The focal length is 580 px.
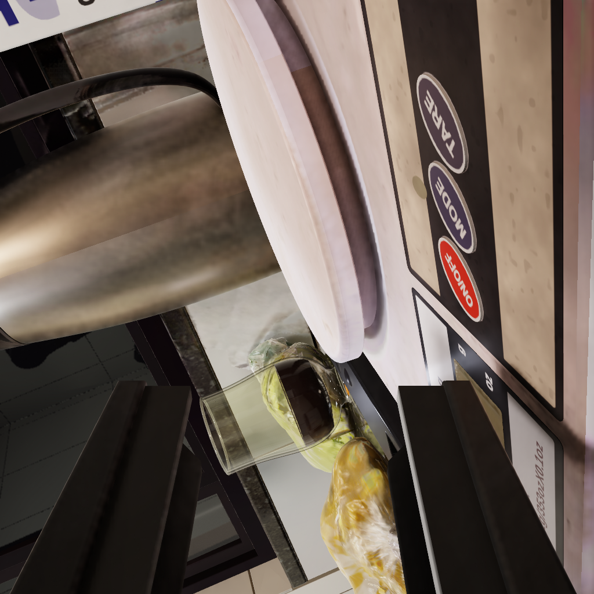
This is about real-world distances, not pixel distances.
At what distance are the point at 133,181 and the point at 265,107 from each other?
0.21 m

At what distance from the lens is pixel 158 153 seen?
1.158 ft

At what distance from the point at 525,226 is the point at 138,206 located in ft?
0.98

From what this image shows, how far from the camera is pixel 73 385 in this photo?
0.63 metres

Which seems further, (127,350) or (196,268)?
(127,350)

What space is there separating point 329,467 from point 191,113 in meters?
0.36

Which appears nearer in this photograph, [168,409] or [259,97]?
[168,409]

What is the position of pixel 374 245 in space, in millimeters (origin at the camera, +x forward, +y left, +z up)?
(163, -22, 15)

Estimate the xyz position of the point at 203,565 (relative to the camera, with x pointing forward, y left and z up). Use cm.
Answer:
(83.0, 13.5, -38.7)

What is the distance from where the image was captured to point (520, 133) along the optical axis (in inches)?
2.94

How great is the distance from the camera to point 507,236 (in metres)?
0.09

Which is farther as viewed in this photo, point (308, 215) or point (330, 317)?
point (330, 317)

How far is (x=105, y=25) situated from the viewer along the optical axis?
410 mm

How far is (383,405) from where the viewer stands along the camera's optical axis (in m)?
0.27

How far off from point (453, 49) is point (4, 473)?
0.72 meters

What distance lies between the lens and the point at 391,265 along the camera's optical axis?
154 mm

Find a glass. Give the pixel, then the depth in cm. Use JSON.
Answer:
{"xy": [252, 428], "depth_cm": 41.4}

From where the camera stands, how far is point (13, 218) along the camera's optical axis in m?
0.35
